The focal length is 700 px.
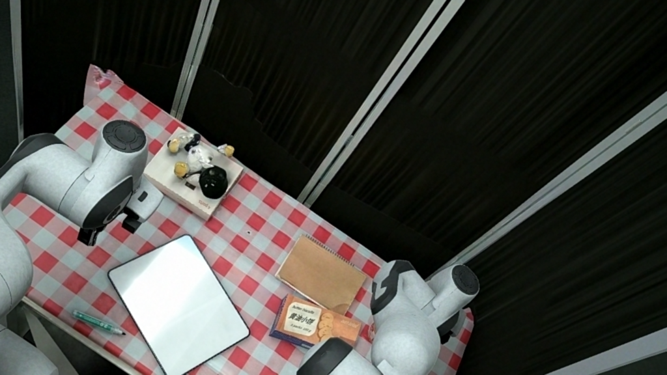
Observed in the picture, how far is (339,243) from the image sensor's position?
1.91 m

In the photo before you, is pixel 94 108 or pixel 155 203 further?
pixel 94 108

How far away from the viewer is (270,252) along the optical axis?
6.006ft

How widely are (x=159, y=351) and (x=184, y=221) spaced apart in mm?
339

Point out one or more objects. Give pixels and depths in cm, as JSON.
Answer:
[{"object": "green marker", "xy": [107, 328], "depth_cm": 158.2}, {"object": "brown spiral notebook", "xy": [341, 282], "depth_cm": 185.0}, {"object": "whiteboard", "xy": [201, 319], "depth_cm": 167.6}, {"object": "white box", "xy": [157, 186], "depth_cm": 178.9}]

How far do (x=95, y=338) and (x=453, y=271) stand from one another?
813mm

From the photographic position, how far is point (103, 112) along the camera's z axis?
72.61 inches

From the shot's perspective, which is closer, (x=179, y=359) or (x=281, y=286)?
(x=179, y=359)

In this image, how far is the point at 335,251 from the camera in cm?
189.9

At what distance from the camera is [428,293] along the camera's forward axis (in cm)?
142.0

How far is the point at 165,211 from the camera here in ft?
5.83

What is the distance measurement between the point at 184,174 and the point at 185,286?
28.1 cm

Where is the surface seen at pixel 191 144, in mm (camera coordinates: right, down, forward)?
(-364, -111, 1794)

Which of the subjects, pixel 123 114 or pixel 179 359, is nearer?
pixel 179 359

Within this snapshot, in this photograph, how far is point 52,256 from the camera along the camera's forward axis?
162.6cm

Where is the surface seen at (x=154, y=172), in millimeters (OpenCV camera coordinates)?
(-452, -37, 1773)

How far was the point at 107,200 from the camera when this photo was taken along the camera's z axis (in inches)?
43.21

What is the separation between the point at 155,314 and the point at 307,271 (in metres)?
0.40
